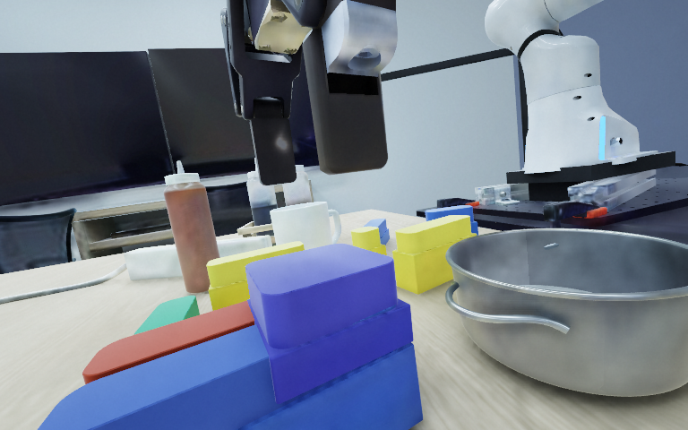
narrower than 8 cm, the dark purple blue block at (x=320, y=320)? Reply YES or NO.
YES
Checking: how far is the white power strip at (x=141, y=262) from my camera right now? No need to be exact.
44 cm.
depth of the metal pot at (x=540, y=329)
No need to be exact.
Maybe 12 cm.
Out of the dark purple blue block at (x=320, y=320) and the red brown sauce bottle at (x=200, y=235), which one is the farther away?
The red brown sauce bottle is the farther one.
